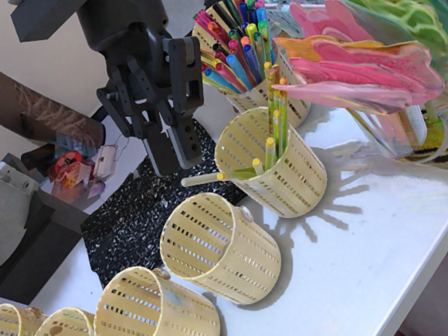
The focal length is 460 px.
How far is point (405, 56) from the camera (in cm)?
31.2
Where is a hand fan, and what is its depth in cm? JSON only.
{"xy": [355, 93], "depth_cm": 35.9}
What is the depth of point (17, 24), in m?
0.380
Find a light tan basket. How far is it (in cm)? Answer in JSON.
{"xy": [185, 318], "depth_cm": 42.6}
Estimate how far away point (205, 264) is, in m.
0.492
